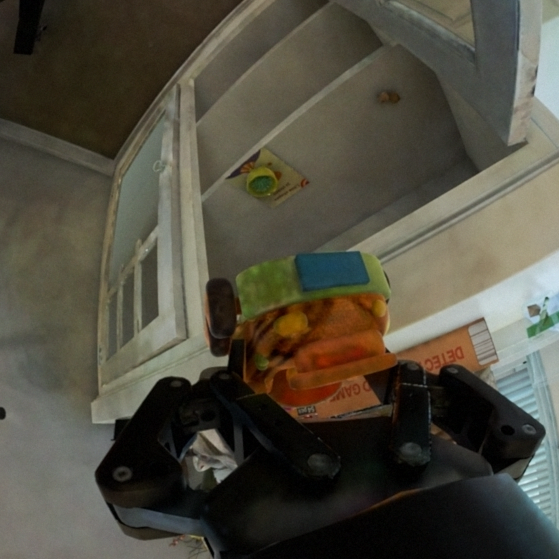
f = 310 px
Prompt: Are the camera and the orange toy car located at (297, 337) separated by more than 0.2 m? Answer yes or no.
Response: no

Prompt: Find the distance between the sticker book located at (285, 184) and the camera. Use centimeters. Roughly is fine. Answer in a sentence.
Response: The camera sees the sticker book located at (285, 184) at a depth of 60 cm.

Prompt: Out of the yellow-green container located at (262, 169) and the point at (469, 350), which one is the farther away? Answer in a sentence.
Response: Comparing how far the yellow-green container located at (262, 169) and the point at (469, 350) are from the camera, the farther is the yellow-green container located at (262, 169).

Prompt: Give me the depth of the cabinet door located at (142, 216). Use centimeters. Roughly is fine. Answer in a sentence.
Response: The estimated depth of the cabinet door located at (142, 216) from the camera is 74 cm.

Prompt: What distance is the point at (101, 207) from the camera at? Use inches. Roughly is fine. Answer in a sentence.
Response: Seen from the camera, the point at (101, 207) lies at a depth of 41 in.

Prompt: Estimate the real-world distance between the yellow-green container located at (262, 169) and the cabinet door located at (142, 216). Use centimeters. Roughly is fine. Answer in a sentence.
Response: The distance of the yellow-green container located at (262, 169) from the cabinet door located at (142, 216) is about 39 cm.

